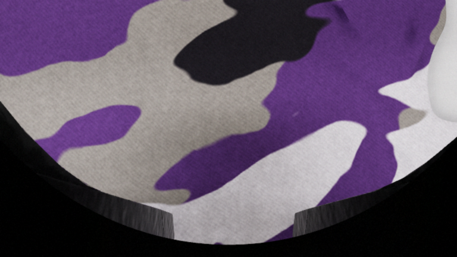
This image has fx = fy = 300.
Q: Relative to my gripper, is the point at (408, 52) on the left or the right?
A: left
B: right
A: B
Q: Aligning with the point at (189, 215). Lateral correction? Vertical correction, in cm?
A: Left by 1.9 centimeters, then down by 1.7 centimeters
Q: How far are the pincers' tips from the point at (132, 91)?
A: 1.3 centimeters
B: 6.9 centimeters
C: 2.3 centimeters
D: 4.0 centimeters
A: B
Q: In the approach direction, what's the distance between the fingertips and the point at (408, 52)?
A: 18.3 centimeters
B: 4.1 centimeters
C: 38.8 centimeters
D: 8.7 centimeters
A: D
Q: I need the approach-axis distance from the fingertips to the point at (189, 215). Report lengths in cm.
A: 1.6 centimeters
Q: How far above or below the gripper's pointing line is the point at (408, 52) in the wrist camera image?
A: down by 4.4 centimeters
B: up by 4.4 centimeters
A: B
